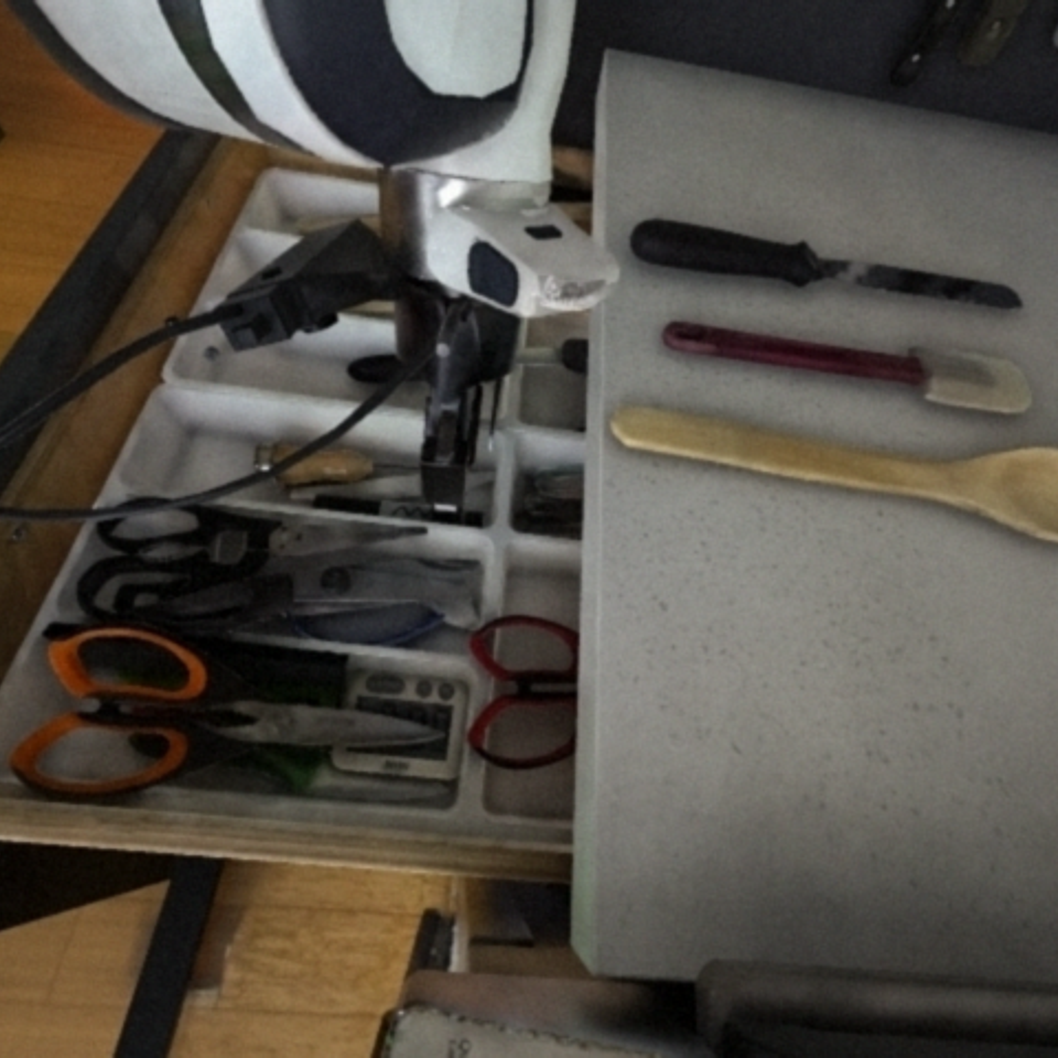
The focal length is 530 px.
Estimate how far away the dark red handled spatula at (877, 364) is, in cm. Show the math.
Actual span: about 23.2 cm
Edge pixels: (665, 327), (1028, 391)
Span in the image = sqrt((1028 - 665)^2 + (391 - 327)^2) = 369 px
Depth = focal length * actual span / span in the image = 530 * 23.2 / 369 = 33.3 cm
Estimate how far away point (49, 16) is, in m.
0.183
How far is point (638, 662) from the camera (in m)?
0.233
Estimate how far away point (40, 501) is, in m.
0.320
